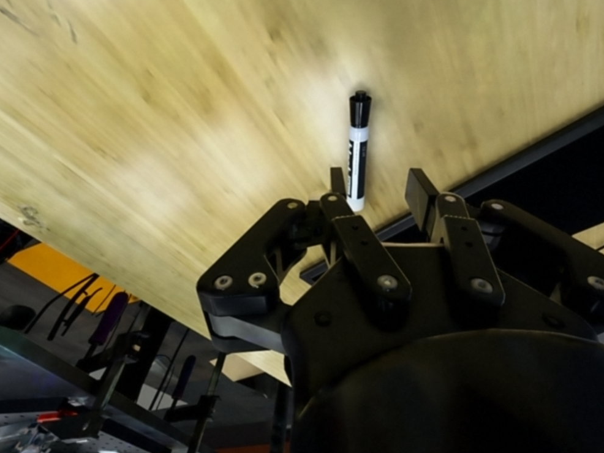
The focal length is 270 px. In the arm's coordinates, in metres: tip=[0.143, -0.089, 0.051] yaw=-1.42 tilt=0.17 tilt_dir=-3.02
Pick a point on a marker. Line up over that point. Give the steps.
Marker: pixel (356, 155)
Going straight down, the gripper lands at: (362, 129)
Error right in the image ≈ -0.004 m
Error up in the image ≈ -0.025 m
Image right, in the arm's axes = (cos(yaw), sin(yaw)) = (cos(-1.42), sin(-1.42)) = (0.150, -0.989)
Image up, in the arm's axes = (-sin(yaw), cos(yaw)) = (0.989, 0.150)
Move = error right × image right + error up × image up = -0.004 × (0.150, -0.989) + (-0.025) × (0.989, 0.150) = (-0.025, 0.000) m
Goal = tip + move = (0.143, -0.089) + (-0.025, 0.000) = (0.118, -0.089) m
Distance to move = √((-0.025)² + 0.000²) = 0.025 m
Already lined up (within 0.02 m)? 0.025 ≥ 0.02, so no
